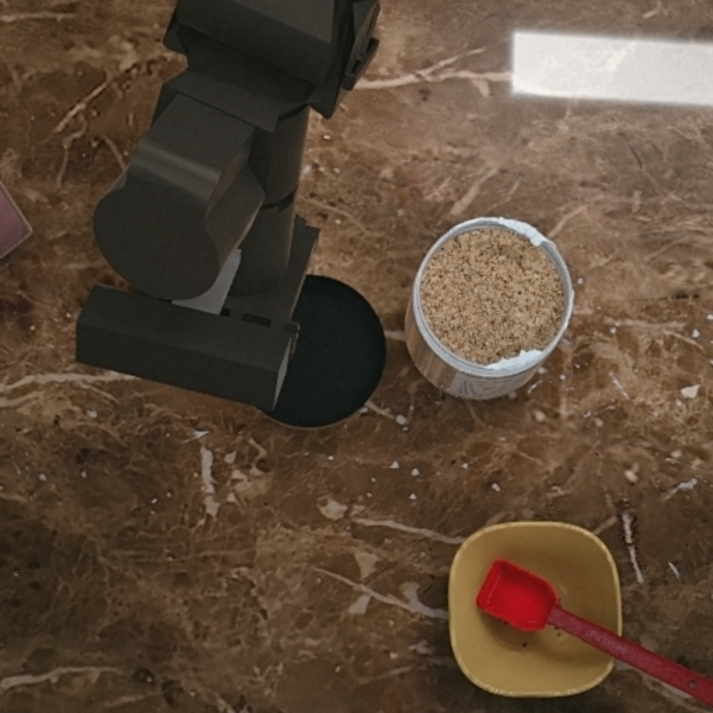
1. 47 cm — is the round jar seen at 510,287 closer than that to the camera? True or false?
False.
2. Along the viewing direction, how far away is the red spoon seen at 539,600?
82.0 cm.
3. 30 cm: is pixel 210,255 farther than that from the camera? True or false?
True.
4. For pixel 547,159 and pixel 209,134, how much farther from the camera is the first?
30.3 cm.
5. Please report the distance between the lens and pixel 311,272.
87.3 cm.
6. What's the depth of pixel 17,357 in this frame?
85.8 cm.
